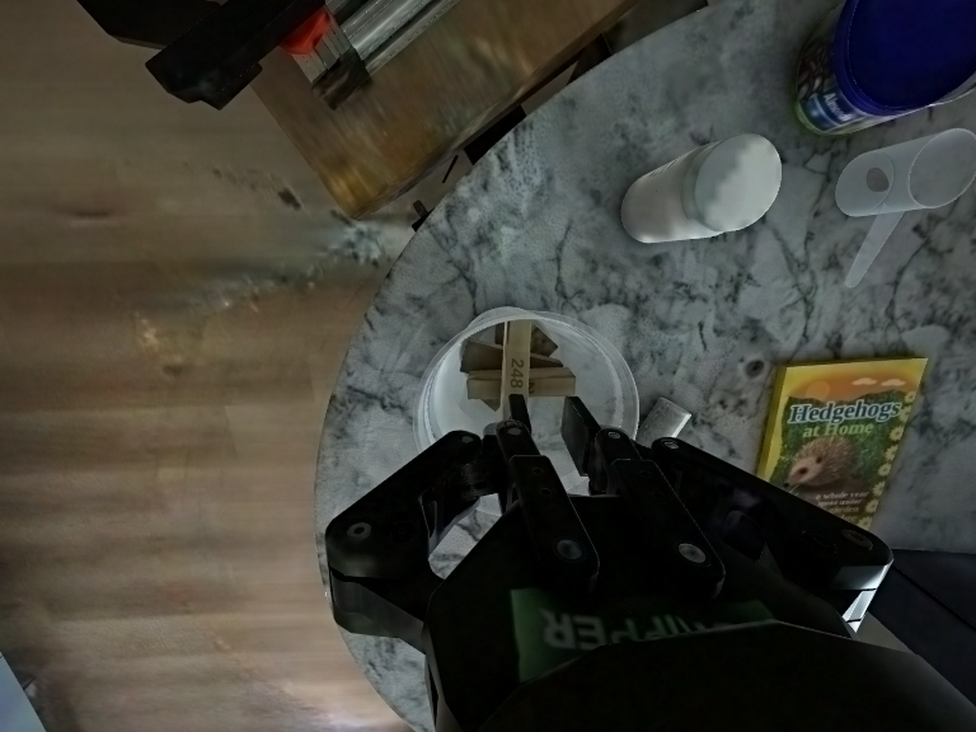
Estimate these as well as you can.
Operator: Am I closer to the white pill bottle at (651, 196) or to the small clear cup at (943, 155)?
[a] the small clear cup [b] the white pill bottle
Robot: [b] the white pill bottle
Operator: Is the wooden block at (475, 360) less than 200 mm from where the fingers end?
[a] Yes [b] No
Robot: [a] Yes
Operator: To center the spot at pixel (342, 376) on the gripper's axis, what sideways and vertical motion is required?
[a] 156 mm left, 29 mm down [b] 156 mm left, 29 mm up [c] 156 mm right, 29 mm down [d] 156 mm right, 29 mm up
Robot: [a] 156 mm left, 29 mm down
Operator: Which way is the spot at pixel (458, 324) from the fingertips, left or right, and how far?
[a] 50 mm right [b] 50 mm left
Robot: [b] 50 mm left
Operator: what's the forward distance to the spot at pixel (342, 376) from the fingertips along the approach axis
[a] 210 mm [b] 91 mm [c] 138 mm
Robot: [c] 138 mm
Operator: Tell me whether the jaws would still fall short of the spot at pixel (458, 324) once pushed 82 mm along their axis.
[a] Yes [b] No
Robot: [a] Yes
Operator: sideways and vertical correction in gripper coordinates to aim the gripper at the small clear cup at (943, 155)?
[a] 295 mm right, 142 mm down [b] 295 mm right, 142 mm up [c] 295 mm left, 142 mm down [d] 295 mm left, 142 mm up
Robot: [b] 295 mm right, 142 mm up
